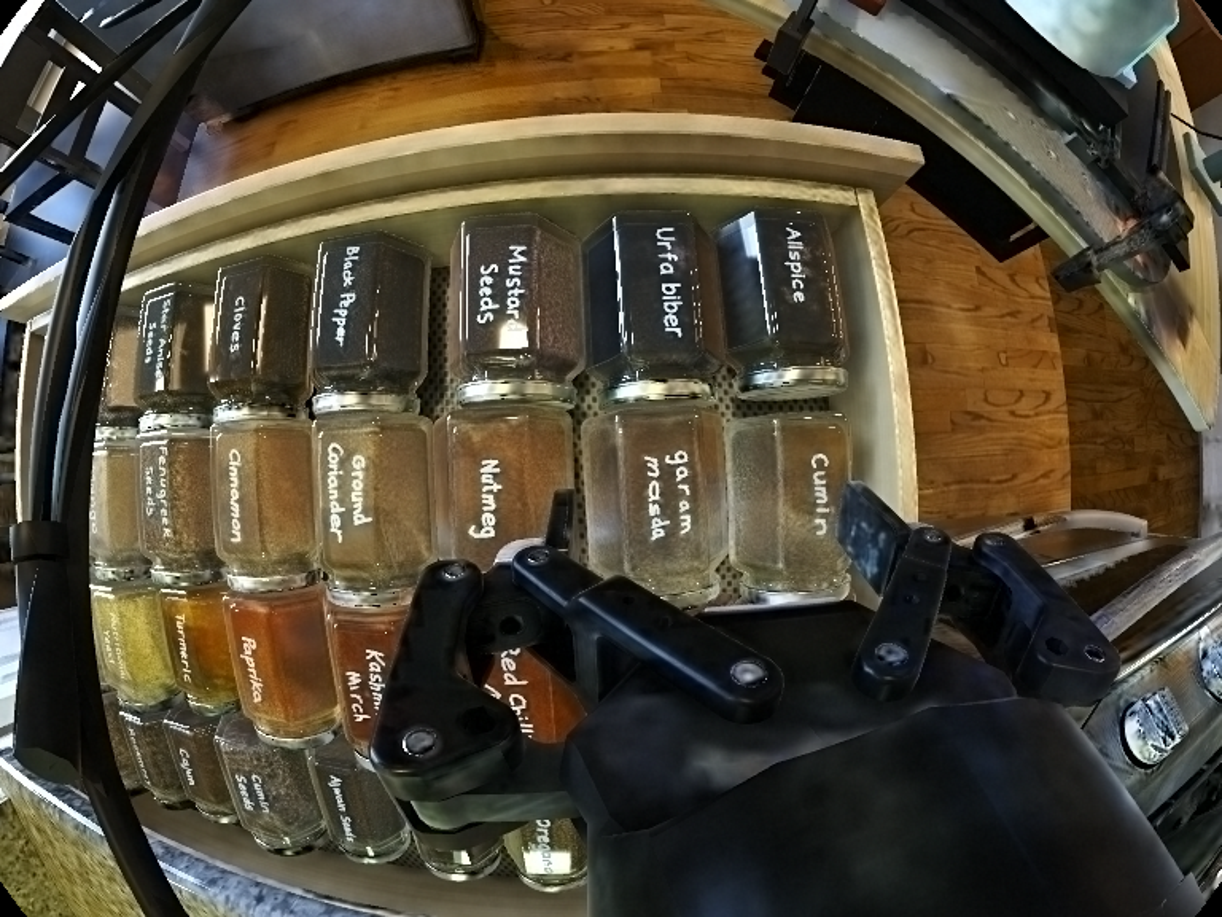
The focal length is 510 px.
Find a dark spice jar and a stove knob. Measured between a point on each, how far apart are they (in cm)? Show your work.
Dark spice jar: pixel (637, 287), depth ~ 23.9 cm
Stove knob: pixel (1132, 714), depth ~ 16.7 cm
Gap across the image ~ 39.2 cm
Depth gap = 23.9 - 16.7 = 7.2 cm
Total distance = sqrt(gap across the image**2 + depth gap**2) = sqrt(39.2**2 + 7.2**2) = 39.9 cm
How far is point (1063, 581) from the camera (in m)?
0.41
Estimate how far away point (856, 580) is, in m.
0.28
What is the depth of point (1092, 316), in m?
1.10
